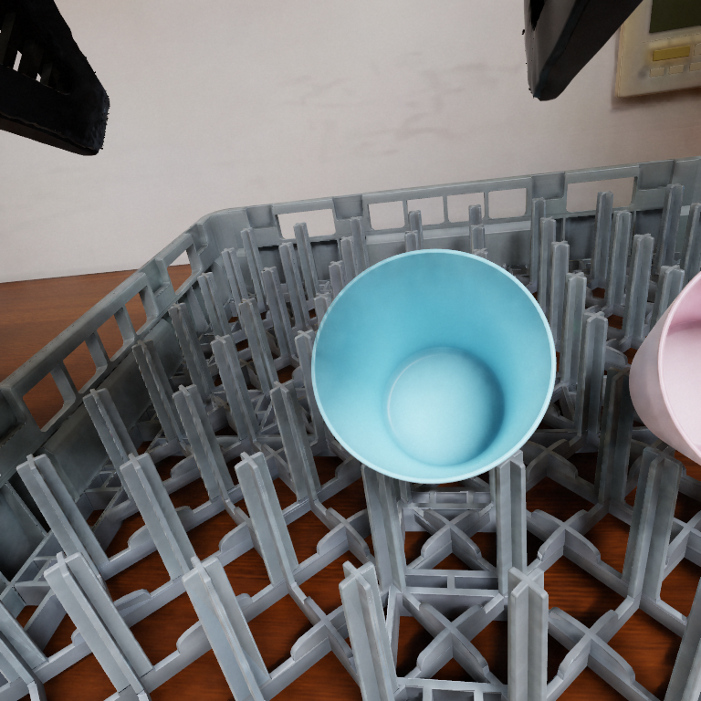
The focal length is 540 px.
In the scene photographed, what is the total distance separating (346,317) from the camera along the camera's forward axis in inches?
7.63

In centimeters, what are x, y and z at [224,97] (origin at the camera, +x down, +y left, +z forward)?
(-29.6, 14.8, 63.3)

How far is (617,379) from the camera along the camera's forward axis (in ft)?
0.770

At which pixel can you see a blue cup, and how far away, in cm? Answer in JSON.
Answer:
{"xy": [383, 362], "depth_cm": 23.9}

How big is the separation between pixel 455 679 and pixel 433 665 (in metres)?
0.019

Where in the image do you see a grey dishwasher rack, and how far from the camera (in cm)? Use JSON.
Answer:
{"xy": [120, 396], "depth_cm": 38.5}

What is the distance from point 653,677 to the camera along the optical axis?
21.9 centimetres

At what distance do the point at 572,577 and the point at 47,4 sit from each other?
0.290 meters

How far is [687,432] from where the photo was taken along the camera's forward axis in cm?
22.4

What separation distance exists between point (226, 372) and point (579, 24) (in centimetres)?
28.8

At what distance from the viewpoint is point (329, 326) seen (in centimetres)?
18.6

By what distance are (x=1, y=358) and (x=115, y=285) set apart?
0.183 meters

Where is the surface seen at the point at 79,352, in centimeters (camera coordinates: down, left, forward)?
(0.2, 28.0, 56.1)

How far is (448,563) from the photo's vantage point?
279mm

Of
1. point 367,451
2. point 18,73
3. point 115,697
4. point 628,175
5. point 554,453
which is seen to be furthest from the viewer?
point 628,175

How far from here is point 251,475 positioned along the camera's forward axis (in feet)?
0.748

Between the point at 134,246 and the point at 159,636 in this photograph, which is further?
the point at 134,246

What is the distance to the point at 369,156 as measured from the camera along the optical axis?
0.647m

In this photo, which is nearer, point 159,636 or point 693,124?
point 159,636
